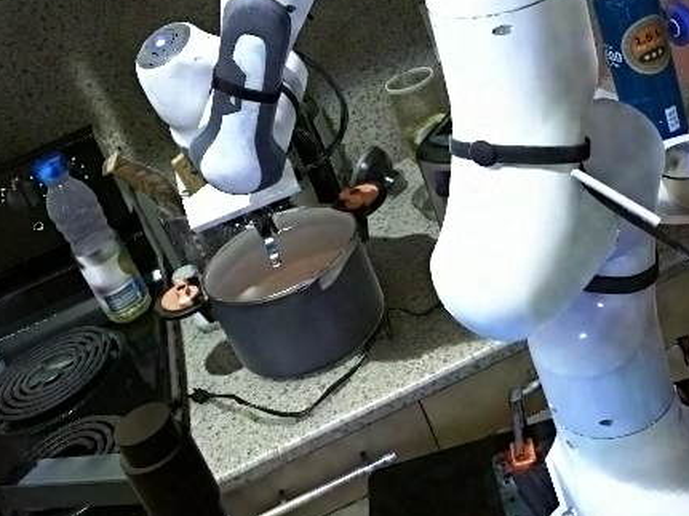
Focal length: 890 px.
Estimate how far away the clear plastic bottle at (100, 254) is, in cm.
139.1
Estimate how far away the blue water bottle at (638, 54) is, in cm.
127.1
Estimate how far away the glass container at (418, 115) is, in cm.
158.4
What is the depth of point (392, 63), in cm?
160.4
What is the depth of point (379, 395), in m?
1.10
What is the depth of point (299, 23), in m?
0.80
